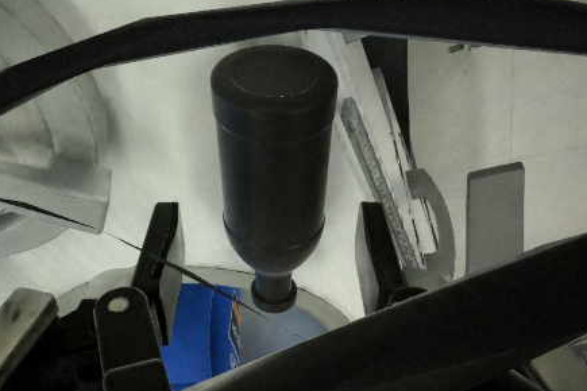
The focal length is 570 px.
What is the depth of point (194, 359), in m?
0.260
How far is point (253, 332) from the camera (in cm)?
36.0
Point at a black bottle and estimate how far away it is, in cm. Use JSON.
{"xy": [297, 93], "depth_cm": 14.4}
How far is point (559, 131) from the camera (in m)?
1.336
